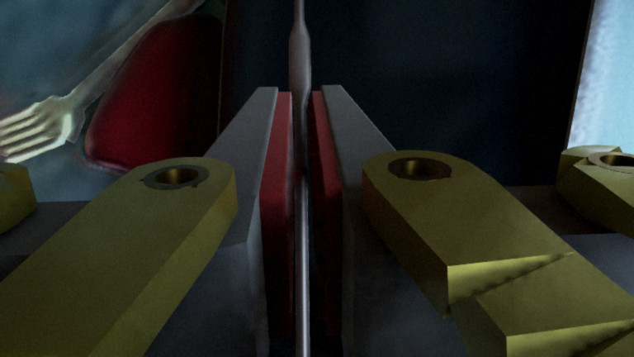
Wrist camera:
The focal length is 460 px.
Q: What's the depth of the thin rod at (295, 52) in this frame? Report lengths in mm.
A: 121
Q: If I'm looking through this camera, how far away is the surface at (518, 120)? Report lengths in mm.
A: 155
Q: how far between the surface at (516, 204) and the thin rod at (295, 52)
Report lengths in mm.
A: 94
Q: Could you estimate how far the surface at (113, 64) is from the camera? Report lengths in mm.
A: 259
